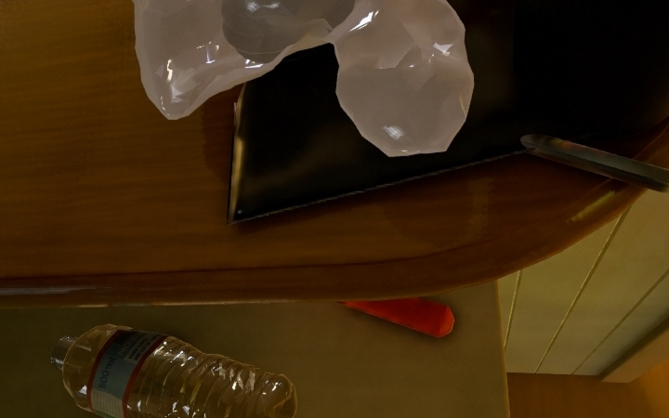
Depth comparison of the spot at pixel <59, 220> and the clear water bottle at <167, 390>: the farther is the clear water bottle at <167, 390>.
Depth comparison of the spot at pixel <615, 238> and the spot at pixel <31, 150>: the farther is the spot at pixel <615, 238>.
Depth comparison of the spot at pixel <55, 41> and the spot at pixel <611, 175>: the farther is the spot at pixel <55, 41>.
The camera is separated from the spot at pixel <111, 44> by 30 centimetres.
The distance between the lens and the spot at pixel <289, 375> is 33 centimetres.
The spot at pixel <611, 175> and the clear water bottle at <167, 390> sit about 27 centimetres from each other.
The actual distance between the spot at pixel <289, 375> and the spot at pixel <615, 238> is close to 35 centimetres.
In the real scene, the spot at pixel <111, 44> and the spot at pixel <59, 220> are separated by 13 centimetres, point to point.
